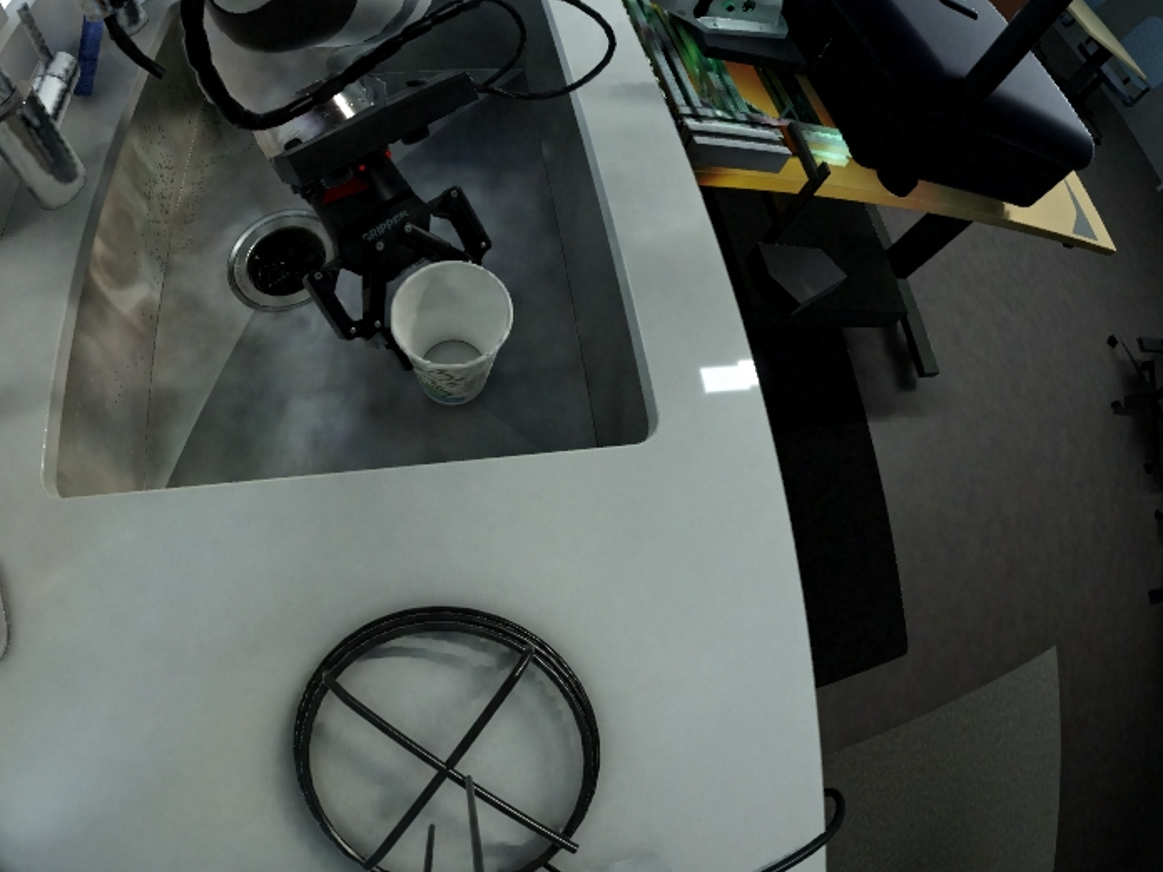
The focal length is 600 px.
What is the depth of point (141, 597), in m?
0.298
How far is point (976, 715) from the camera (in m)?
1.195
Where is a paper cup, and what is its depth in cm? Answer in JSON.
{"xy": [451, 344], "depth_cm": 52.2}
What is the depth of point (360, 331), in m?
0.422
